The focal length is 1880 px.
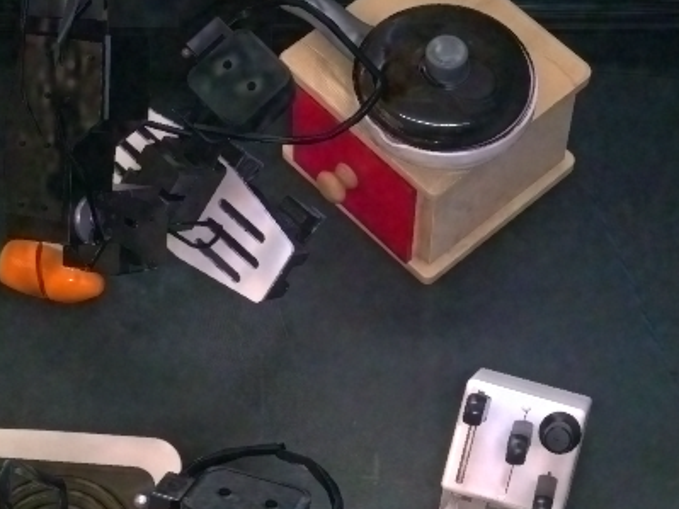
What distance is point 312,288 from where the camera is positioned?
1.26 metres

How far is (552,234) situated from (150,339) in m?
0.28

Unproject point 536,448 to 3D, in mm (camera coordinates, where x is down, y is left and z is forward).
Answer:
(110, -112, 1066)

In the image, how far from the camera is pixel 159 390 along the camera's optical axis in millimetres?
1221

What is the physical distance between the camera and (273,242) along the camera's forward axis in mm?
1076

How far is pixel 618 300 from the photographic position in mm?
1262

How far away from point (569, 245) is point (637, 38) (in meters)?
0.19

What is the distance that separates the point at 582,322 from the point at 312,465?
47.8 centimetres

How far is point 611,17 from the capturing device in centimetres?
136.8

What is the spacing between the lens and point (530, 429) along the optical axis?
40.99 inches

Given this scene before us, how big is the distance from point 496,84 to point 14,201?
1.075ft

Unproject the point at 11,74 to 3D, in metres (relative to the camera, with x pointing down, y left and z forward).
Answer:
(-0.130, 0.236, 1.356)

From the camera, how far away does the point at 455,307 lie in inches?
49.49

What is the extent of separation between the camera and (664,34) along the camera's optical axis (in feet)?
4.54

